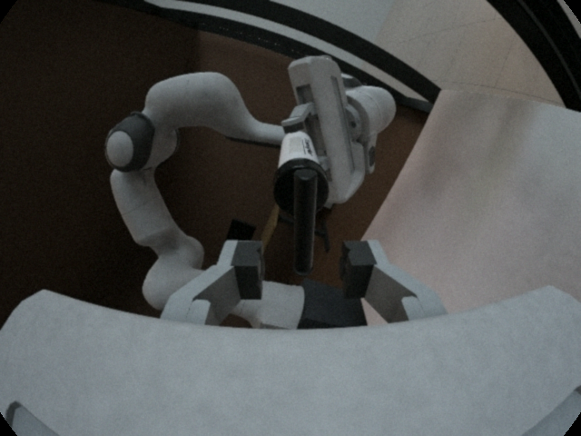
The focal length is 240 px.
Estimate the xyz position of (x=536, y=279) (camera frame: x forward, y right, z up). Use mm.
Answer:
(146, 246, -62)

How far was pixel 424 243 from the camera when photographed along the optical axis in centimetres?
34.7

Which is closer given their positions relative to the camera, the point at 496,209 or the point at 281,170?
the point at 281,170

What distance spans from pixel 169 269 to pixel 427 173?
57.4cm

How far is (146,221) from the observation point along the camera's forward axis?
0.47 meters

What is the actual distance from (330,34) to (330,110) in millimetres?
1048

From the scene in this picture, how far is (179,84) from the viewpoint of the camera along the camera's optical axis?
364mm

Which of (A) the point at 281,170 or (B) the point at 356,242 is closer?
(B) the point at 356,242

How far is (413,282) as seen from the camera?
6.9 cm

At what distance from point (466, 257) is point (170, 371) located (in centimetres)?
33.5

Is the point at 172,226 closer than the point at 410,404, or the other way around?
the point at 410,404

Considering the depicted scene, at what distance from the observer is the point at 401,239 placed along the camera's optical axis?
1.351ft

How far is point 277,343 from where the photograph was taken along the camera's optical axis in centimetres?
4.5

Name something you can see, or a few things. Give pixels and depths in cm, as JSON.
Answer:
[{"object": "white air pump", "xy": [304, 170], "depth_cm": 11.4}]

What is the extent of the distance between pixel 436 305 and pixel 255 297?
63 mm

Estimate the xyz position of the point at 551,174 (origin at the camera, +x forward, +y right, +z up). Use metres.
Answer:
(0.149, 0.288, 0.048)

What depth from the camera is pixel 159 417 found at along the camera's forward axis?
1.10 inches

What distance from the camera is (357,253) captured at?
0.278 ft
